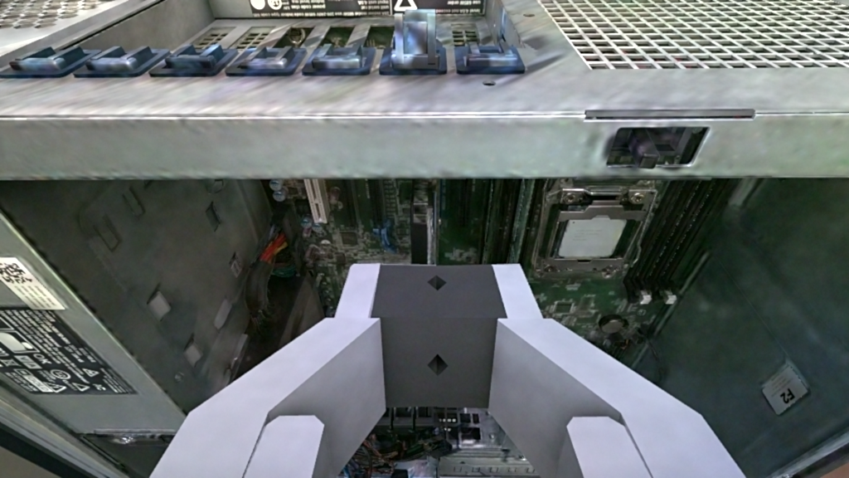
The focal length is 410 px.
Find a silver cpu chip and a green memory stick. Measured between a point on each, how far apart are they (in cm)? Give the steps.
Silver cpu chip: at (592, 246), depth ≈ 30.5 cm
Green memory stick: at (516, 246), depth ≈ 28.1 cm
Gap in the image plane ≈ 6.2 cm
Depth gap = 30.5 - 28.1 = 2.4 cm
Distance = sqrt(gap in the image plane^2 + depth gap^2) = sqrt(6.2^2 + 2.4^2) = 6.6 cm
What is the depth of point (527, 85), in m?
0.10
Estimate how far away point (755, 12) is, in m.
0.15
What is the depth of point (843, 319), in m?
0.21
